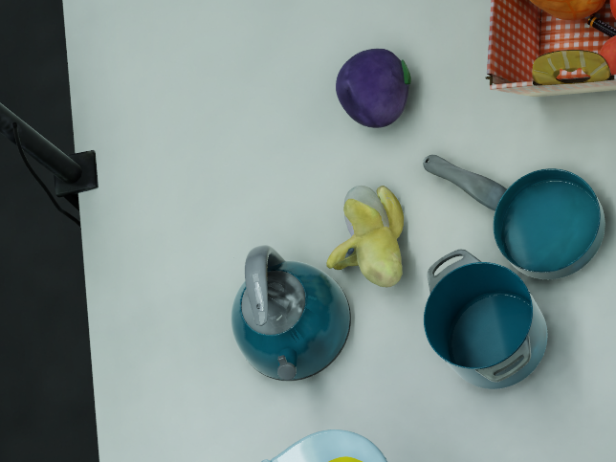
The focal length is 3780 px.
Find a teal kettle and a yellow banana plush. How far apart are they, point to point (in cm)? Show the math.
Teal kettle: pixel (296, 358), depth: about 384.4 cm
Yellow banana plush: pixel (371, 237), depth: about 387.6 cm
Difference in the image plane: about 14.4 cm
Depth difference = 387.6 - 384.4 = 3.2 cm
Total distance = sqrt(difference in the image plane^2 + depth difference^2) = sqrt(14.4^2 + 3.2^2) = 14.8 cm
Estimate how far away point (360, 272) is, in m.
3.921
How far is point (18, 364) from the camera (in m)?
4.862
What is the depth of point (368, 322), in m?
3.898
